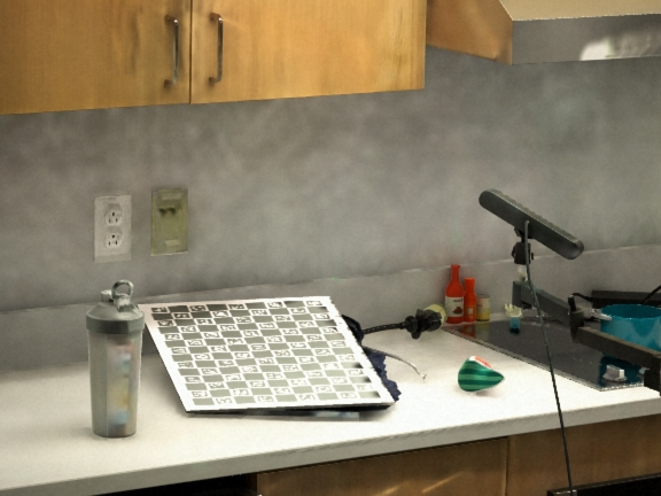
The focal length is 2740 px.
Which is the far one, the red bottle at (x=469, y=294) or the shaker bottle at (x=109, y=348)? The red bottle is deeper.
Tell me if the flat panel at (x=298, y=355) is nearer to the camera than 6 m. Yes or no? yes
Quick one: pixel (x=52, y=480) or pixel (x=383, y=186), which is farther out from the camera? It would be pixel (x=383, y=186).
